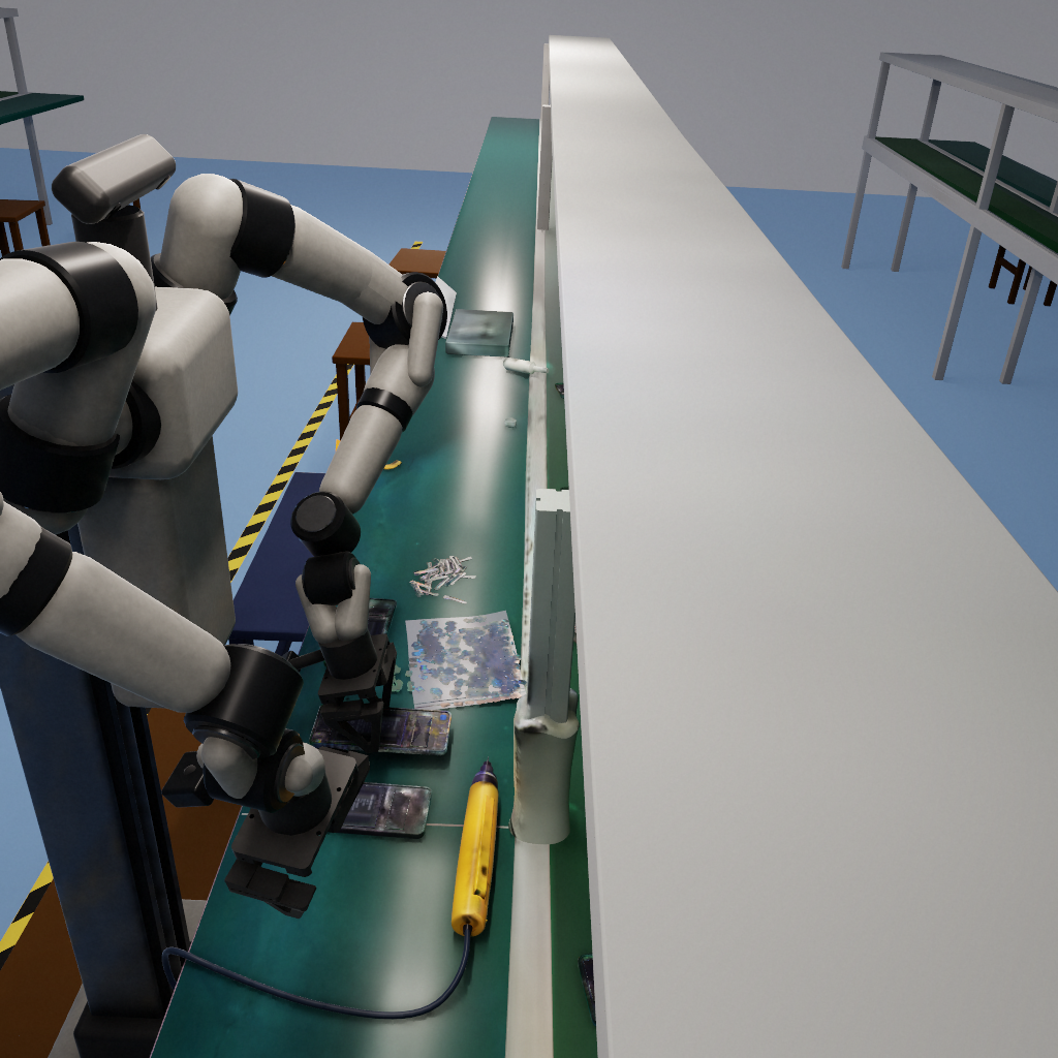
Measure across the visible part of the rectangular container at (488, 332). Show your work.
True size ≈ 15.1 cm
Opposite edges: (449, 331), (511, 334)
Size in pixels = √((511 − 449)² + (334 − 331)²) = 62 px
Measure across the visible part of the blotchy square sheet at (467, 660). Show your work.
True size ≈ 15.0 cm
Opposite edges: (408, 666), (519, 655)
Size in pixels = √((519 − 408)² + (666 − 655)²) = 112 px
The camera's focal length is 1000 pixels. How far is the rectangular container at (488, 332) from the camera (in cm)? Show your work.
Depth = focal length × true size ÷ size in pixels = 1000 × 15.1 ÷ 62 = 243.5 cm
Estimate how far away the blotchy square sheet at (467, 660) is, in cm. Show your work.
Depth = focal length × true size ÷ size in pixels = 1000 × 15.0 ÷ 112 = 133.9 cm
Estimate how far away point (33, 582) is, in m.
0.568
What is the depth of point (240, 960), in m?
0.946
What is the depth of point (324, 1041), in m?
0.879
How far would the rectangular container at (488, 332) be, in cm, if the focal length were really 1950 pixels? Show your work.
Depth = focal length × true size ÷ size in pixels = 1950 × 15.1 ÷ 62 = 474.9 cm
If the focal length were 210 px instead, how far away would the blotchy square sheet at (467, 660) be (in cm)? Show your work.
Depth = focal length × true size ÷ size in pixels = 210 × 15.0 ÷ 112 = 28.1 cm
